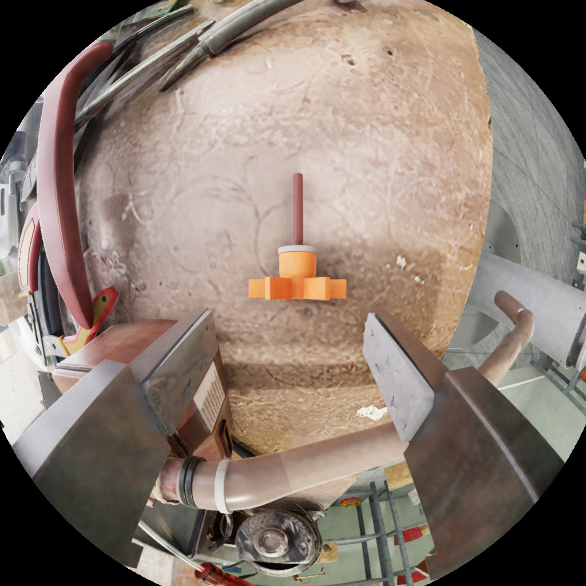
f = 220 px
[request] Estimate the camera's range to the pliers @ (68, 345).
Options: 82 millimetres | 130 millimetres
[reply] 82 millimetres
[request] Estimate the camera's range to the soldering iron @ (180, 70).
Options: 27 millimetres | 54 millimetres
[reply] 54 millimetres
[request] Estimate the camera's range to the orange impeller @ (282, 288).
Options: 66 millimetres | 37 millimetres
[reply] 66 millimetres
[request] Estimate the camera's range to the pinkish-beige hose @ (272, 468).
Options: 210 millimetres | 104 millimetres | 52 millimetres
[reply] 52 millimetres
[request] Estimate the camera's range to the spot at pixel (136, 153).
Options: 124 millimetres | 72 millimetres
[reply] 72 millimetres
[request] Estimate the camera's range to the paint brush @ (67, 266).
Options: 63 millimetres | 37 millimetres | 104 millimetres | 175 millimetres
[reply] 63 millimetres
